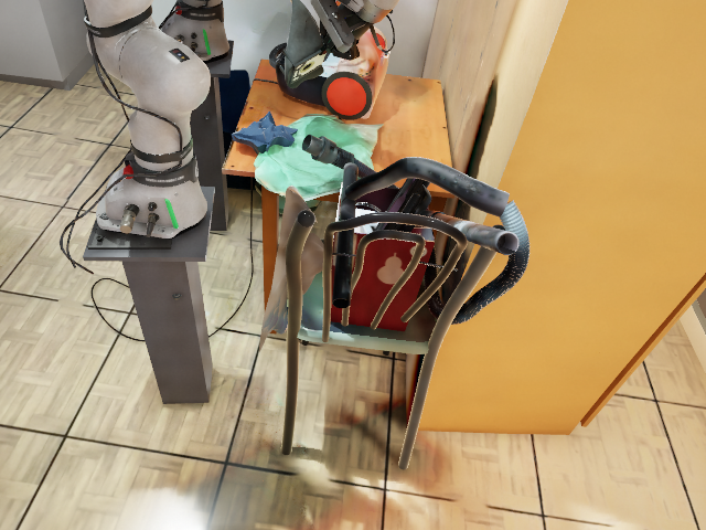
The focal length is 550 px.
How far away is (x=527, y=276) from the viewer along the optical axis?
1188 mm

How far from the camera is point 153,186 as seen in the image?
1.066 meters

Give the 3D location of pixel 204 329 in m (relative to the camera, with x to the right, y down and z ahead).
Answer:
(-0.414, 0.180, 1.529)

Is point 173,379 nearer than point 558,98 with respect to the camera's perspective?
No

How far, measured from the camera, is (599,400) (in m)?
1.586

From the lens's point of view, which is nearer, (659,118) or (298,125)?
(659,118)

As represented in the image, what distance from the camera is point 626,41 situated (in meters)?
0.818

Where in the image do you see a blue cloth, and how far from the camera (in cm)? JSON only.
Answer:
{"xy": [253, 134], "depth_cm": 135.2}

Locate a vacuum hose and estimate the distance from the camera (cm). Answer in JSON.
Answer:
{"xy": [488, 197], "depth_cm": 87.3}

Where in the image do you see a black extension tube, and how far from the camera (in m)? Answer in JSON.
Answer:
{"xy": [341, 272], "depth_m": 0.993}

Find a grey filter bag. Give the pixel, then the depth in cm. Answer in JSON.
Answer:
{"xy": [300, 61], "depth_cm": 121.6}

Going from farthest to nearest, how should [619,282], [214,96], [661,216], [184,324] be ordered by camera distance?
[214,96], [184,324], [619,282], [661,216]

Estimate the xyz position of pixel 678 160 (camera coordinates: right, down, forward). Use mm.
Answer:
(576, -184, 968)

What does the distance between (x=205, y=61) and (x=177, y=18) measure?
0.138 meters

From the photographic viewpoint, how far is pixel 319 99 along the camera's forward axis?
5.064ft

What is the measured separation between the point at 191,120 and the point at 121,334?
73.0 cm

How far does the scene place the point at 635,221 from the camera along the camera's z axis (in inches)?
42.20

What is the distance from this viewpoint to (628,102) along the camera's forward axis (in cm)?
88.8

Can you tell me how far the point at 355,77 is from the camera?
1452 mm

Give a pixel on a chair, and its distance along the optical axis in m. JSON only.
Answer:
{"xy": [417, 335], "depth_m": 1.296}

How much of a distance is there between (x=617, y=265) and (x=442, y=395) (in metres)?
0.605

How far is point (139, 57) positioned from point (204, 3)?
2.649 ft
